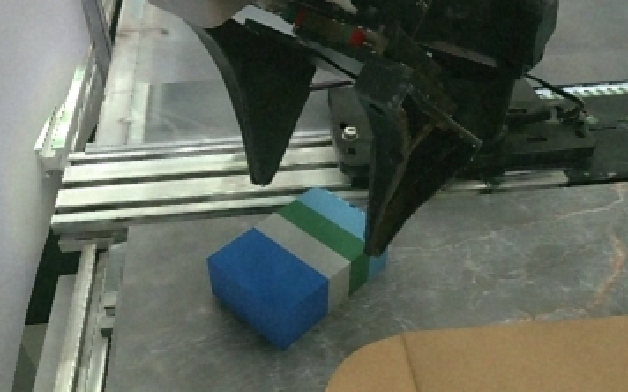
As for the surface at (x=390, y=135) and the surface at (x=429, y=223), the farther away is the surface at (x=429, y=223).
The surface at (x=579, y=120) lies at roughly 0.475 m from the camera.
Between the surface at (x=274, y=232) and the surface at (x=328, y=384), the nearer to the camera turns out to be the surface at (x=328, y=384).
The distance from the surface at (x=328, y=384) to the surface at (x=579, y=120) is 0.303 m.
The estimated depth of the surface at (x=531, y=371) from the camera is 0.323 m.
